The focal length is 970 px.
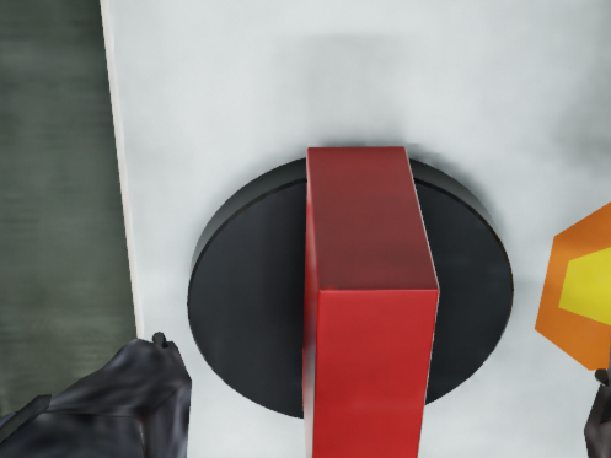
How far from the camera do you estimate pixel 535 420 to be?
0.111 metres

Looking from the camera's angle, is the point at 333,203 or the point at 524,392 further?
the point at 524,392

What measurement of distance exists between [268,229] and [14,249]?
0.049 m

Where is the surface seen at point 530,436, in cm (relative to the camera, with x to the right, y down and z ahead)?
(2.6, 2.4, 11.3)

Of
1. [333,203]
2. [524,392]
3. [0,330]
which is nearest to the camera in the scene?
[333,203]

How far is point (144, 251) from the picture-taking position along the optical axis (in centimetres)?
9.5

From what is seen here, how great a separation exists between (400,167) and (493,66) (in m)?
0.012

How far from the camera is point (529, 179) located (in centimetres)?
9.2

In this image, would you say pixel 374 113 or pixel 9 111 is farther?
pixel 9 111

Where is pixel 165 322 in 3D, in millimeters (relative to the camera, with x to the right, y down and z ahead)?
(-15, 10, 101)

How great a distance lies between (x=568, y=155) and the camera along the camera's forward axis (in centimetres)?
9.1

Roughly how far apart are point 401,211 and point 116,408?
0.028 meters

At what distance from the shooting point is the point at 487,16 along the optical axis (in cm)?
8.3

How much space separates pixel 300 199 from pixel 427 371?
0.068ft

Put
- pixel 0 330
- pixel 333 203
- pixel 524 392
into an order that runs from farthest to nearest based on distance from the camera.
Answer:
pixel 0 330 > pixel 524 392 > pixel 333 203

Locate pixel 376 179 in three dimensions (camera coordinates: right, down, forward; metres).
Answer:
(0.006, -0.004, 0.084)

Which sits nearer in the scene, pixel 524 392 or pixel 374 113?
pixel 374 113

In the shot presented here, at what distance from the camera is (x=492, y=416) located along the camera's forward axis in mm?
111

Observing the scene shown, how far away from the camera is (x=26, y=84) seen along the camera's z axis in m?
0.111

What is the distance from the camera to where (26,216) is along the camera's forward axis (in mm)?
122

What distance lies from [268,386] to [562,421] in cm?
3.5

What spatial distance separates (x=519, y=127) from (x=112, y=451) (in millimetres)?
48

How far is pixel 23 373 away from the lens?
137 millimetres
